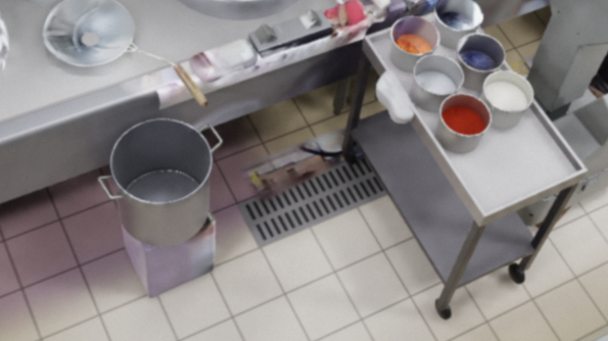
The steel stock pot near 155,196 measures 0.3 meters across.
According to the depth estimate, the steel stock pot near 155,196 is 3.3 meters from the camera.
